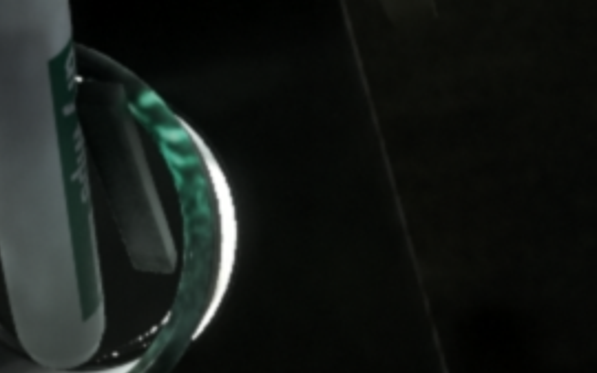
What is the distance between the spot at column 65, row 80 and the marker seen at column 34, row 239, measured point to point? Tell me briefly.
Roughly 3.2 cm.
How much distance separates the camera from the spot at column 9, row 283? Tell me briefly.
Close to 24.7 cm.
Tell me the distance from the viewpoint to the marker seen at column 34, row 239. Tell me briefly.
I'd estimate 23.4 cm.
What's the distance from my viewpoint to the spot at column 560, row 38? Tell me briefly.
111.9 cm.
Compute the depth of the spot at column 3, row 188 in camera coordinates. Tell me briefly.
I'd estimate 22.6 cm.
For this photo, is the spot at column 529, row 279 or the spot at column 65, row 80 closer to the camera? Tell me briefly.
The closer one is the spot at column 65, row 80.
